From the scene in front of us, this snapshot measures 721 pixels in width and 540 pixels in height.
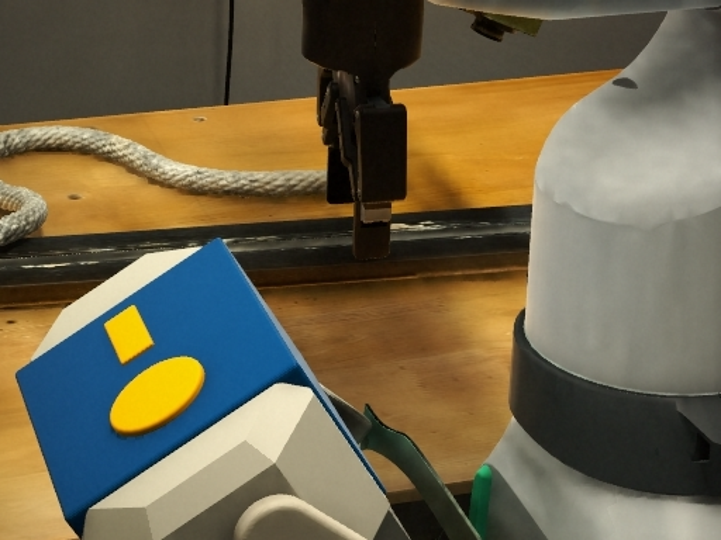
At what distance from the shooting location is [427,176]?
62.05 inches

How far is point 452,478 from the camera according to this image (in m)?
1.178

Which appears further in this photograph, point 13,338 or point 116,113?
point 116,113

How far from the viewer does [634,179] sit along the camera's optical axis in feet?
2.685

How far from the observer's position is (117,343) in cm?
82.6

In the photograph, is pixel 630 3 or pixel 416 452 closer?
pixel 630 3

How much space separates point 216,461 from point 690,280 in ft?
0.657

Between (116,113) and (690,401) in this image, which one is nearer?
(690,401)

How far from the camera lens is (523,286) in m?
1.407

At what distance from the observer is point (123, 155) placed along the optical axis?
5.161 feet

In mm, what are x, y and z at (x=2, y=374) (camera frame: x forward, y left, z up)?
(1279, 207, -60)

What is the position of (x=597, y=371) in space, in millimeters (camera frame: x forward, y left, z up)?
(848, -91, -39)

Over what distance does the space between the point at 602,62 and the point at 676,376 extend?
1119 mm

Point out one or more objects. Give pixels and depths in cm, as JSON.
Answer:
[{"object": "blue faceted box", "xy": [195, 428], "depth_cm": 75.5}, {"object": "white flexible rope", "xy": [166, 173], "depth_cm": 154.1}]

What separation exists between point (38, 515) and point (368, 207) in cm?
31.8

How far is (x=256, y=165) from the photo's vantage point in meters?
1.589

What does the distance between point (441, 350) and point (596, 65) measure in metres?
0.672

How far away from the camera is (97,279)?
53.72 inches
